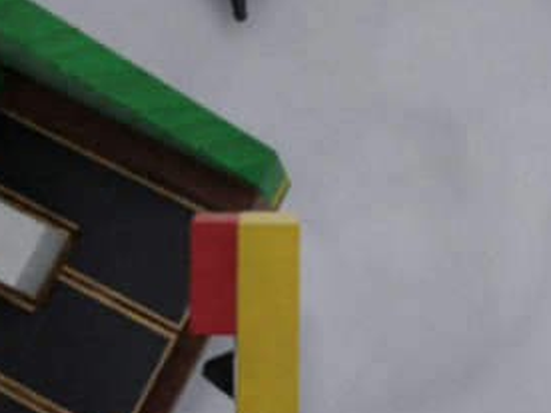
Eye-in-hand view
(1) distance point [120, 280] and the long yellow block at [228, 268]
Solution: The distance separating point [120, 280] and the long yellow block at [228, 268] is roughly 8.7 centimeters.
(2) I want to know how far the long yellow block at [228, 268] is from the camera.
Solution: The depth at the long yellow block at [228, 268] is 14.4 centimeters.
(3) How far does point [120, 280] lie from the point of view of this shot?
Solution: The camera's distance to point [120, 280] comes out to 22.7 centimeters.
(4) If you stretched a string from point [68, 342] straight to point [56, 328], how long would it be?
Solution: The estimated distance from point [56, 328] to point [68, 342] is 0.4 centimeters.
